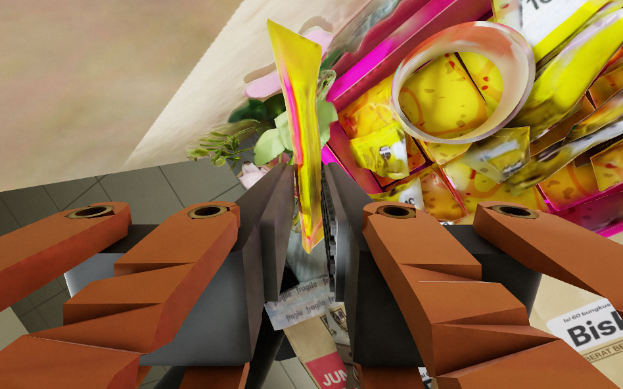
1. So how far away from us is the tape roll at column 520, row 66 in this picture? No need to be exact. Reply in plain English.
The tape roll at column 520, row 66 sits about 16 cm away.
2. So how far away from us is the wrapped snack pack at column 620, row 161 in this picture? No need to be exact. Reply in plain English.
The wrapped snack pack at column 620, row 161 sits about 18 cm away.
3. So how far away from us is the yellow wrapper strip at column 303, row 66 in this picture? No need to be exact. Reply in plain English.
The yellow wrapper strip at column 303, row 66 sits about 9 cm away.
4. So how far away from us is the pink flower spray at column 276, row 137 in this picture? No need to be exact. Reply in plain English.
The pink flower spray at column 276, row 137 sits about 19 cm away.
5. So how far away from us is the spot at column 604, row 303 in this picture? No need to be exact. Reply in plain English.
The spot at column 604, row 303 sits about 28 cm away.
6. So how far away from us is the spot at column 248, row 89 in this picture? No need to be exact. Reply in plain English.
The spot at column 248, row 89 sits about 17 cm away.
